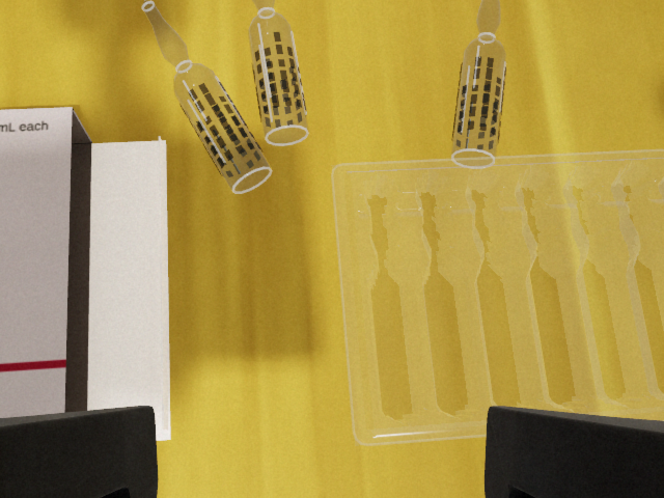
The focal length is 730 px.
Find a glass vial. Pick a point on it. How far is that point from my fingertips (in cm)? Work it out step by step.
Where the fingertips would meet: at (320, 447), depth ~ 11.2 cm
Glass vial: at (472, 101), depth ~ 26.5 cm
Ahead = object depth - fingertip depth = 26.5 - 11.2 = 15.3 cm
Right of the fingertips ~ 5.3 cm
Down from the fingertips ~ -8.4 cm
Total distance = sqrt(ahead**2 + right**2 + down**2) = sqrt(15.3**2 + 5.3**2 + (-8.4)**2) = 18.2 cm
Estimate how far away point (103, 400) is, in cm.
23.8
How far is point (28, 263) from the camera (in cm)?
22.4
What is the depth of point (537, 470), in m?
0.085
